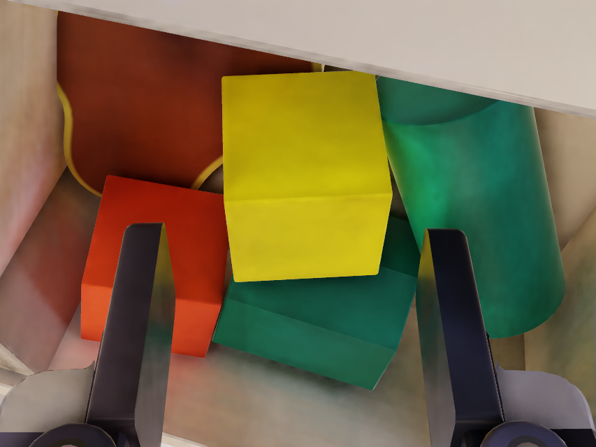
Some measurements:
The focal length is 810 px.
Along the camera's viewing axis, the yellow cube at (x=314, y=211) is 14 centimeters out.
The actual distance between the yellow cube at (x=314, y=211) and the spot at pixel (x=112, y=188) is close to 6 centimeters.
The spot at pixel (x=290, y=404) has a depth from the camera of 19 centimeters.
Along the camera's viewing axis, the spot at pixel (x=112, y=188) is 18 centimeters out.
Of the two, the spot at pixel (x=403, y=156) and the spot at pixel (x=128, y=152), the one nearest the camera is the spot at pixel (x=403, y=156).
Between the spot at pixel (x=138, y=154) and the spot at pixel (x=339, y=73), the one closer to the camera is the spot at pixel (x=339, y=73).
Relative to the camera, the spot at pixel (x=228, y=368) sits at a depth of 19 centimeters.
As the crow flies, the spot at pixel (x=403, y=156) to the spot at pixel (x=290, y=404) is 7 centimeters.
